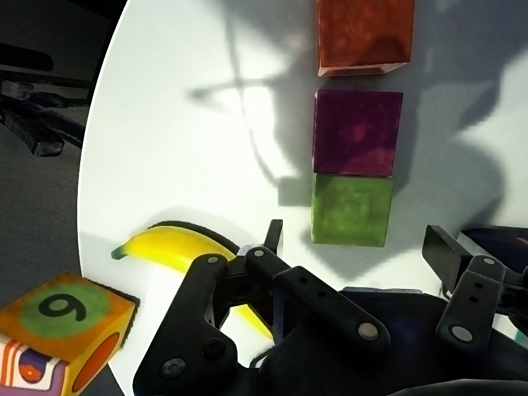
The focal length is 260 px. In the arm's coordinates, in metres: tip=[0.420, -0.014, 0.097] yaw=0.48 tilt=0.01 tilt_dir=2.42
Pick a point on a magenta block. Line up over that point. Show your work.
Magenta block: at (356, 148)
Going straight down, the gripper lands at: (345, 215)
Error right in the picture ≈ 0.003 m
Error up in the picture ≈ 0.048 m
Picture right, in the arm's axes = (cos(yaw), sin(yaw)) = (cos(0.48), sin(0.48)) = (0.887, 0.462)
Picture up, in the arm's axes = (-sin(yaw), cos(yaw)) = (-0.462, 0.887)
Move = error right × picture right + error up × picture up = 0.003 × (0.887, 0.462) + 0.048 × (-0.462, 0.887) = (-0.020, 0.044) m
Target = tip + move = (0.420, -0.014) + (-0.020, 0.044) = (0.400, 0.030) m
Distance to move = √((-0.020)² + 0.044²) = 0.048 m
Already lined up (within 0.02 m)? 0.048 ≥ 0.02, so no
